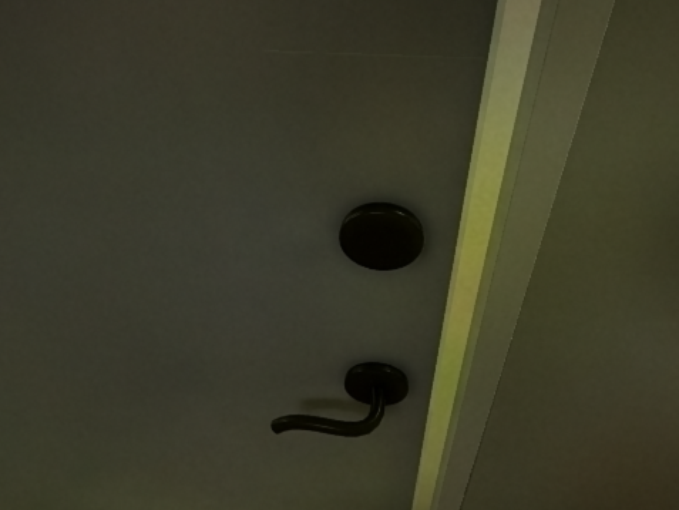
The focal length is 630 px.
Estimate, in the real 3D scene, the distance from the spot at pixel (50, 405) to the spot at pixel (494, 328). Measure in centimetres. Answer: 59.3 cm
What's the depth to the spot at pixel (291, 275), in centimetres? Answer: 50.9 cm
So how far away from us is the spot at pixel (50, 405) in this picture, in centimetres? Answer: 73.4 cm
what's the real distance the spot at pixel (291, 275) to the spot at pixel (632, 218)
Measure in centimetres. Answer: 28.6 cm
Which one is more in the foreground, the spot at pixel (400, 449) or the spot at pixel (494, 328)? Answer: the spot at pixel (494, 328)
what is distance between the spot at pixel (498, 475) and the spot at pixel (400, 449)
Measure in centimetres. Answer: 24.1 cm
